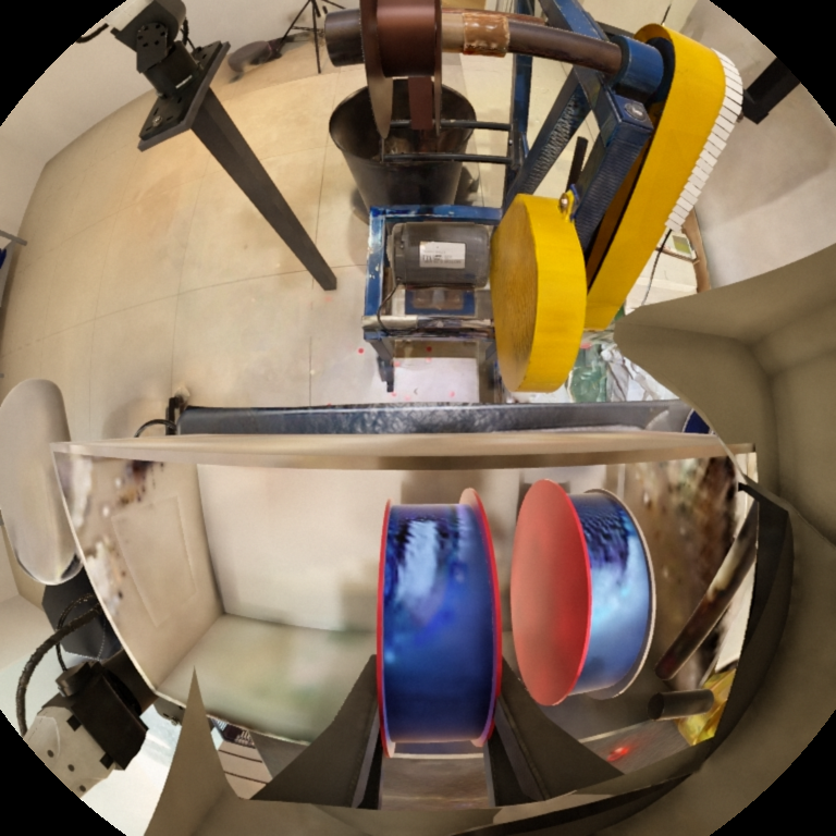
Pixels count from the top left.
From the wrist camera, does the brown ribbon roll at (403,40) show up left or right of the gripper? Use a full sentence. In this image, the brown ribbon roll at (403,40) sits on the gripper's left.
What is the forward (approach-axis) distance from the jaw tips to the brown ribbon roll at (403,40)? Use a full sentence. In the gripper's forward direction, the gap from the tips to the brown ribbon roll at (403,40) measures 16.3 centimetres.
